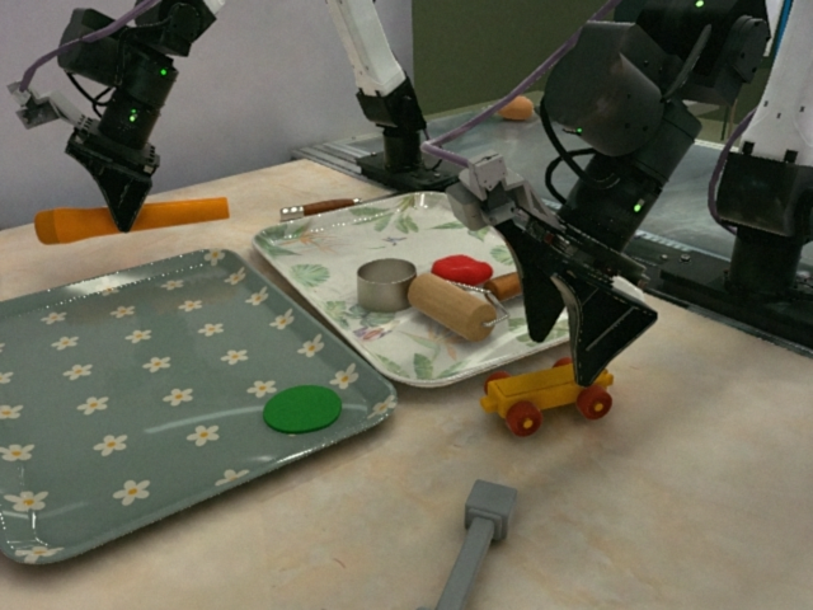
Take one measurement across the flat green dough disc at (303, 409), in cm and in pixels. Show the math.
Actual span ~ 6.8 cm
Endpoints: (263, 409), (341, 409)
Span in the image = 341 - 263 = 78 px
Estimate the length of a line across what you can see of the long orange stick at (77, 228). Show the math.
Actual span ~ 4.1 cm
Endpoints: (74, 208), (80, 241)
Span in the image = sqrt((80 - 74)**2 + (241 - 208)**2) = 34 px
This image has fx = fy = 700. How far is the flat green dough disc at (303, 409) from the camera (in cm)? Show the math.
Distance from the camera = focal length * actual span / span in the image = 700 * 6.8 / 78 = 61.0 cm
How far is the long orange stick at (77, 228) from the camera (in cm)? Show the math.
Distance from the camera = focal length * actual span / span in the image = 700 * 4.1 / 34 = 84.4 cm
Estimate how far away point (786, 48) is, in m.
0.618
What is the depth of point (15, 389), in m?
0.655
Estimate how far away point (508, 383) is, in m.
0.580
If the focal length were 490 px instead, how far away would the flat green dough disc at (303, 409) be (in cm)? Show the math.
Distance from the camera = focal length * actual span / span in the image = 490 * 6.8 / 78 = 42.7 cm
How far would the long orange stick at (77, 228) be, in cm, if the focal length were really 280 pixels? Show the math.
Distance from the camera = focal length * actual span / span in the image = 280 * 4.1 / 34 = 33.8 cm
